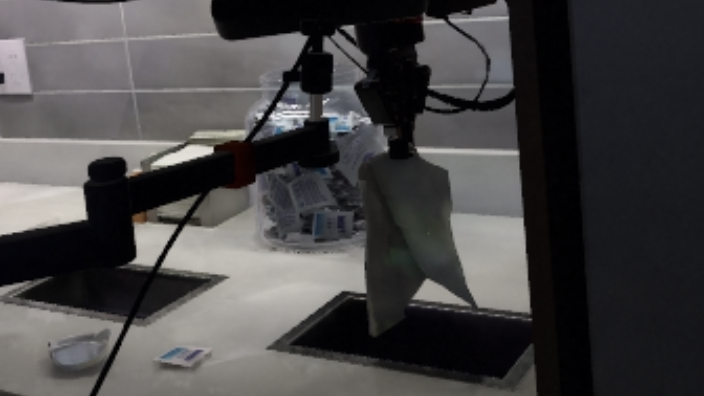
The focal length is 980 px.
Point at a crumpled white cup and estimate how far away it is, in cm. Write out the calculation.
Location: (66, 355)
Edges: (50, 357), (110, 344)
Apparent span = √((110 - 50)² + (357 - 344)²) = 61 px
Real span ≈ 7.1 cm
Distance = focal length × real span / apparent span = 980 × 7.1 / 61 = 114.1 cm
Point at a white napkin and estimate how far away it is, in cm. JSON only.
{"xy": [415, 239], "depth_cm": 112.0}
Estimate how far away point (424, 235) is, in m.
1.10
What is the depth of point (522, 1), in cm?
70.5
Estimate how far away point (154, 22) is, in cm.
186.2
